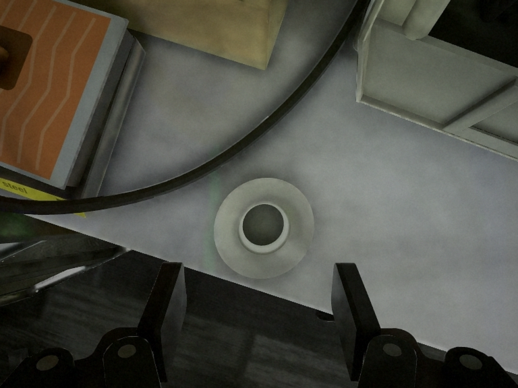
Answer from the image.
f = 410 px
In the wrist image, what vertical offset does point 5,72 have from the end effector's pointing axis? (in cm) Answer: 6.6 up
Figure out the distance from the fingertips to the white spool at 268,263. (in cm) Digits only. Answer: 1.7
Operator question: is point 5,72 on the right of the gripper? Reply YES or NO. Answer: NO
